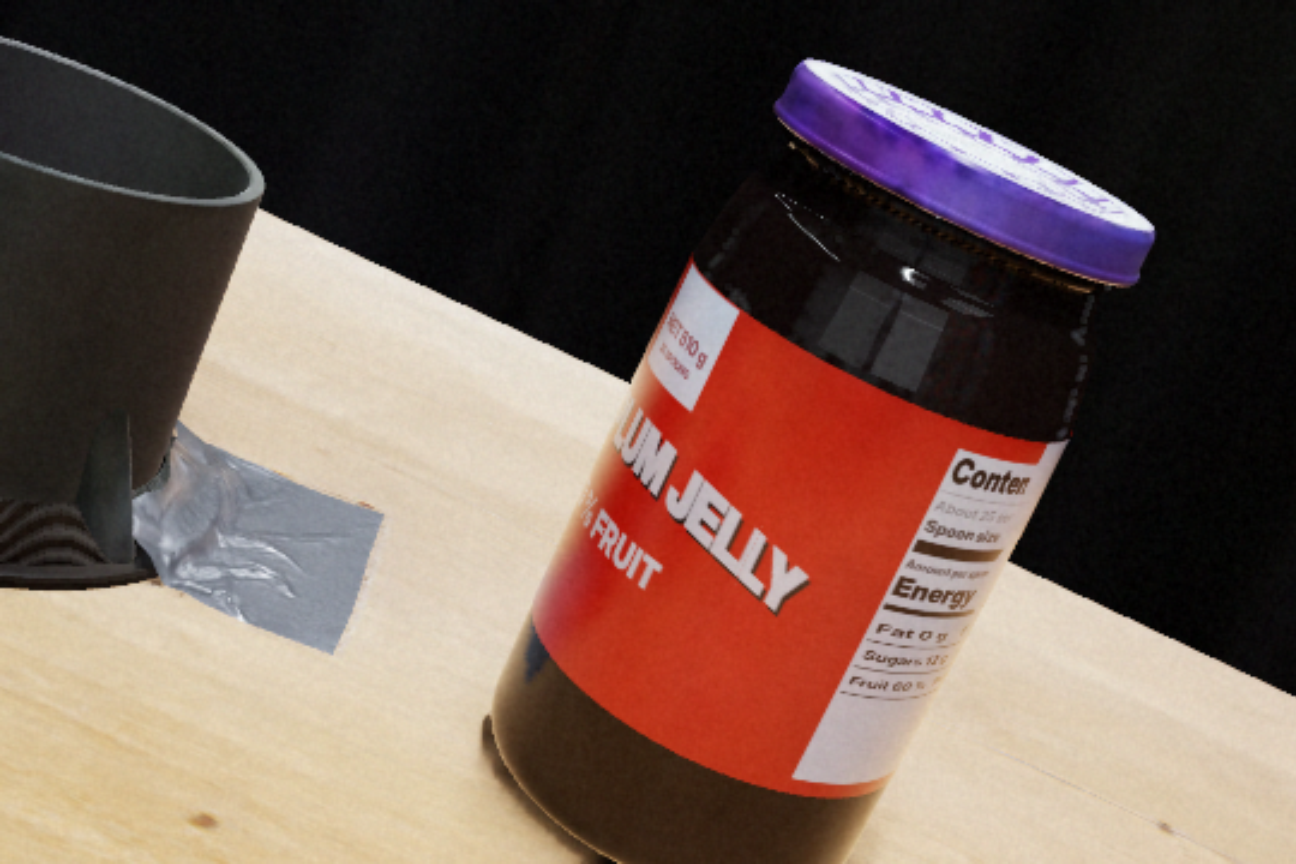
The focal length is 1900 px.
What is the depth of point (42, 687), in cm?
29.4
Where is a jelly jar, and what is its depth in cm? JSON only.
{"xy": [865, 543], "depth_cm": 29.6}
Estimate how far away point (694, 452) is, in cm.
30.1
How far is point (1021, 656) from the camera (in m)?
0.51
